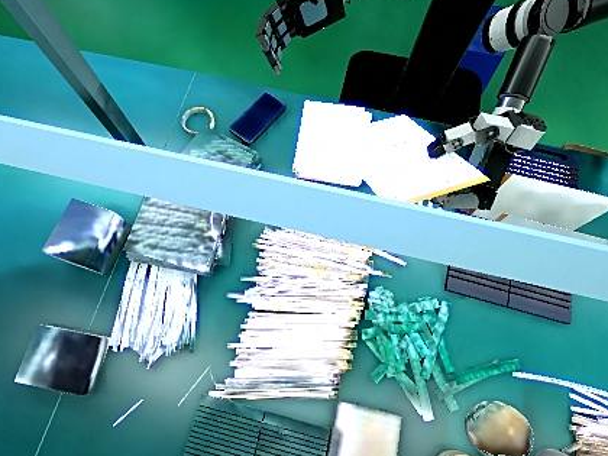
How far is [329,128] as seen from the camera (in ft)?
3.011

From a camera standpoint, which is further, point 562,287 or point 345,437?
point 345,437

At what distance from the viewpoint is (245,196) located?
258mm

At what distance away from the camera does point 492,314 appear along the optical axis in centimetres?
75.2

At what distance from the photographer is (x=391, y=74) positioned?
4.756 ft

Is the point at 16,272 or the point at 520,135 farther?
the point at 16,272

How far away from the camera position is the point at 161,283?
0.735 metres

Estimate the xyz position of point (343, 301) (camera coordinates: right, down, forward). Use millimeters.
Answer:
(88, 172, 733)

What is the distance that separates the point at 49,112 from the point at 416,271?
3.588 feet

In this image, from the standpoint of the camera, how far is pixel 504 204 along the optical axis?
772 mm

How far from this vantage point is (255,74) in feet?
6.427

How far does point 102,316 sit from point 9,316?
21.8 cm

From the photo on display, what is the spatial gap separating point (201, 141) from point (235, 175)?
2.239ft

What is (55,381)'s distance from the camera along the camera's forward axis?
0.630m

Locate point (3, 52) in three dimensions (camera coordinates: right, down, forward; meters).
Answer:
(-0.918, -0.529, 1.000)

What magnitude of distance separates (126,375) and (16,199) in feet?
1.828

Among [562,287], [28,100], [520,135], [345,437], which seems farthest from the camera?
[28,100]

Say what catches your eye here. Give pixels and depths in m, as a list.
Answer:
- white strips (171, 296): 0.721 m
- dark blue phone (261, 122): 0.912 m
